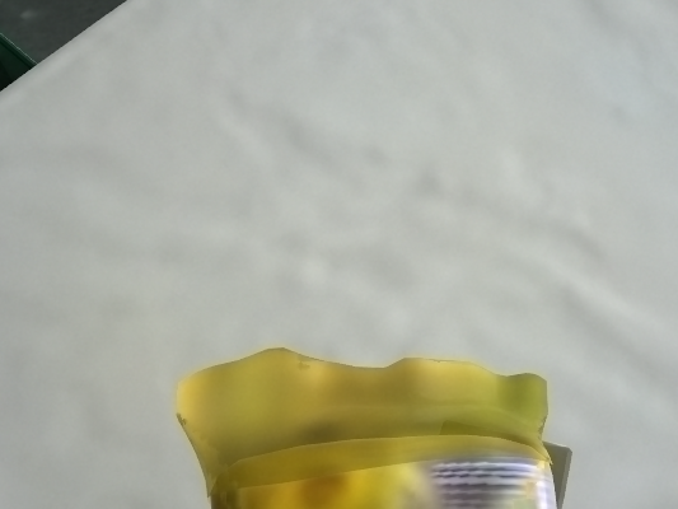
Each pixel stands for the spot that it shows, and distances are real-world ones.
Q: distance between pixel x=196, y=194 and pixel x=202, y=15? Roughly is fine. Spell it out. six inches
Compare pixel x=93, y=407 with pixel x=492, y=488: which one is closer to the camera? pixel x=492, y=488
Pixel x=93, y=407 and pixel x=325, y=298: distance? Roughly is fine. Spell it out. five inches
